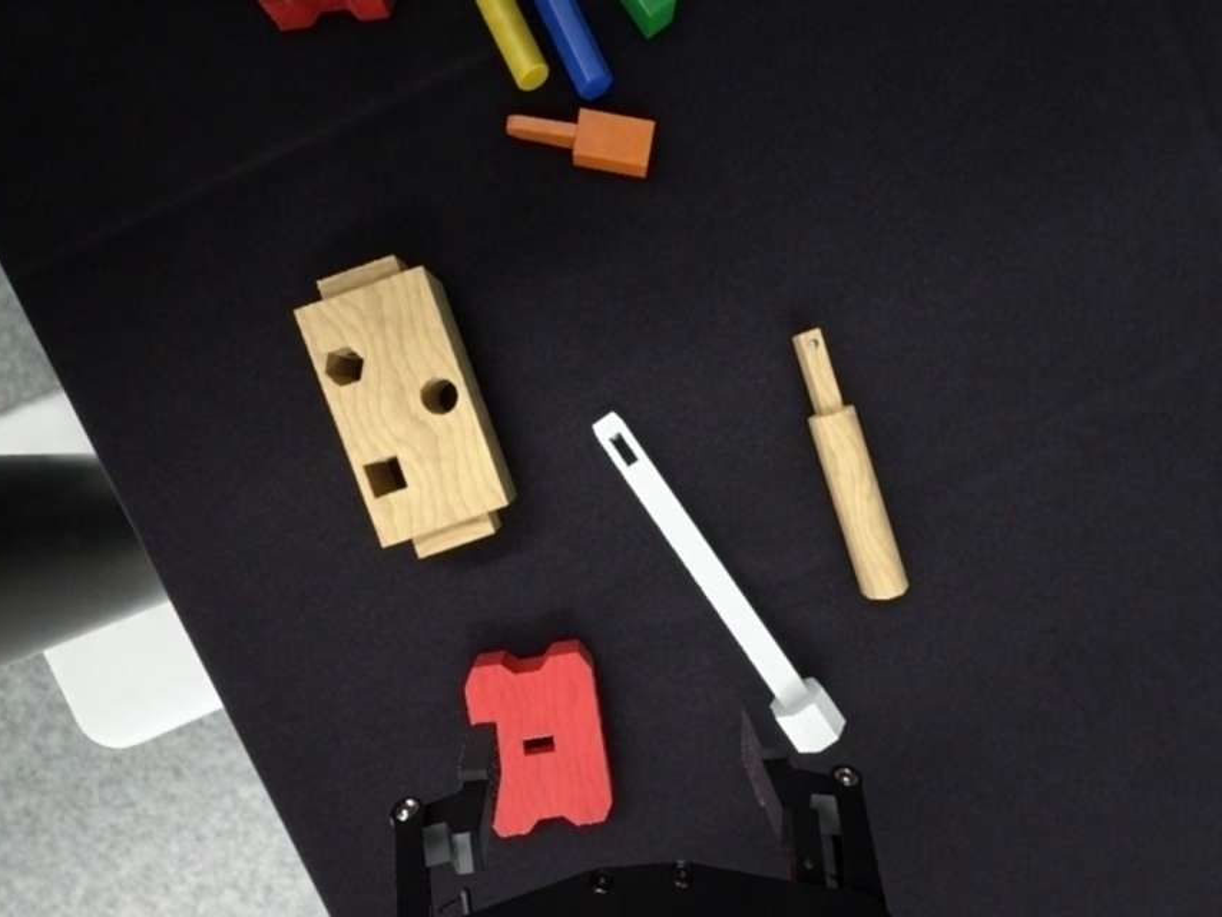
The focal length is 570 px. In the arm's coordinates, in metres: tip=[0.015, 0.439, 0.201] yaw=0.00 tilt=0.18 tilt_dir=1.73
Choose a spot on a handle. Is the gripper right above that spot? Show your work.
Handle: at (871, 573)
Where the gripper would land: (611, 609)
Gap right in the picture: about 0.122 m
Gap up in the picture: about 0.017 m
Picture right, in the arm's axes = (cos(yaw), sin(yaw)) = (cos(0.00), sin(0.00)) = (1.000, 0.000)
Picture up, in the arm's axes = (-sin(yaw), cos(yaw)) = (0.000, 1.000)
Move = gap right * picture right + gap up * picture up = 0.122 * (1.000, 0.000) + 0.017 * (0.000, 1.000) = (0.122, 0.017) m
New position = tip + move = (0.015, 0.439) + (0.122, 0.017) = (0.137, 0.456) m
Distance to move = sqrt(0.122^2 + 0.017^2) = 0.123 m
Lined up (within 0.02 m)? 0.123 >= 0.02, so no
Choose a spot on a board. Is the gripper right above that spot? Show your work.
Board: at (398, 351)
Where the gripper would land: (611, 609)
Gap right in the picture: about -0.086 m
Gap up in the picture: about 0.127 m
Picture right, in the arm's axes = (cos(yaw), sin(yaw)) = (cos(0.00), sin(0.00)) = (1.000, 0.000)
Picture up, in the arm's axes = (-sin(yaw), cos(yaw)) = (0.000, 1.000)
Move = gap right * picture right + gap up * picture up = -0.086 * (1.000, 0.000) + 0.127 * (0.000, 1.000) = (-0.086, 0.127) m
New position = tip + move = (0.015, 0.439) + (-0.086, 0.127) = (-0.071, 0.566) m
Distance to move = sqrt((-0.086)^2 + 0.127^2) = 0.153 m
Lined up (within 0.02 m)? 0.153 >= 0.02, so no
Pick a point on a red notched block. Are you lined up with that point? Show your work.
Red notched block: at (537, 697)
Where the gripper would land: (611, 609)
Gap right in the picture: about -0.036 m
Gap up in the picture: about -0.034 m
Picture right, in the arm's axes = (cos(yaw), sin(yaw)) = (cos(0.00), sin(0.00)) = (1.000, 0.000)
Picture up, in the arm's axes = (-sin(yaw), cos(yaw)) = (0.000, 1.000)
Move = gap right * picture right + gap up * picture up = -0.036 * (1.000, 0.000) + (-0.034) * (0.000, 1.000) = (-0.036, -0.034) m
New position = tip + move = (0.015, 0.439) + (-0.036, -0.034) = (-0.021, 0.405) m
Distance to move = sqrt((-0.036)^2 + (-0.034)^2) = 0.050 m
Lined up (within 0.02 m)? 0.050 >= 0.02, so no
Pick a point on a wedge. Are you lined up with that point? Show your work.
Wedge: at (605, 143)
Where the gripper would land: (611, 609)
Gap right in the picture: about 0.007 m
Gap up in the picture: about 0.218 m
Picture right, in the arm's axes = (cos(yaw), sin(yaw)) = (cos(0.00), sin(0.00)) = (1.000, 0.000)
Picture up, in the arm's axes = (-sin(yaw), cos(yaw)) = (0.000, 1.000)
Move = gap right * picture right + gap up * picture up = 0.007 * (1.000, 0.000) + 0.218 * (0.000, 1.000) = (0.007, 0.218) m
New position = tip + move = (0.015, 0.439) + (0.007, 0.218) = (0.022, 0.657) m
Distance to move = sqrt(0.007^2 + 0.218^2) = 0.218 m
Lined up (within 0.02 m)? 0.218 >= 0.02, so no
